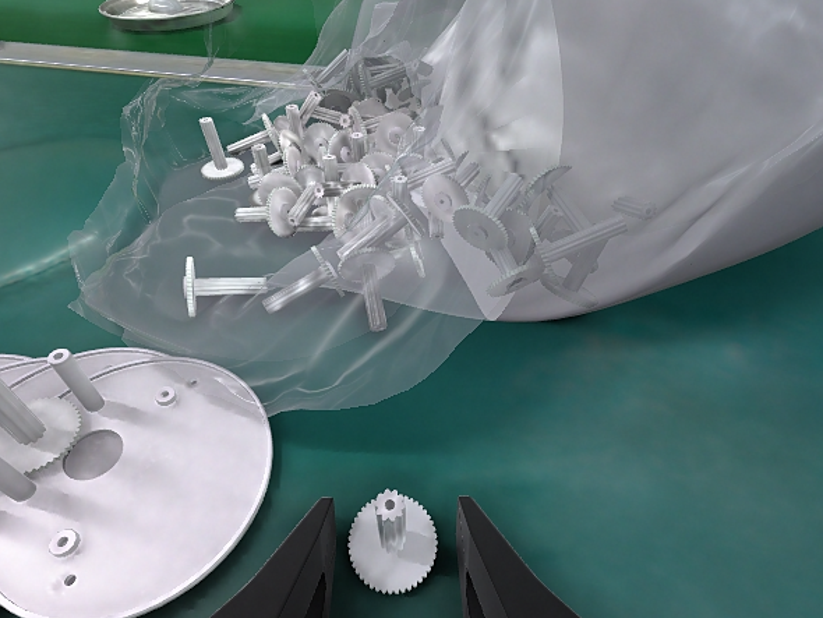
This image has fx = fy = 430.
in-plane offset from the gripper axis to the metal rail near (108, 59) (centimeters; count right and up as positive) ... -23.0, 15.4
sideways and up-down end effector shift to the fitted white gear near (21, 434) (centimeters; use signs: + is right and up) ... -9.0, 1.8
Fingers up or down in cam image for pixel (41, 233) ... up
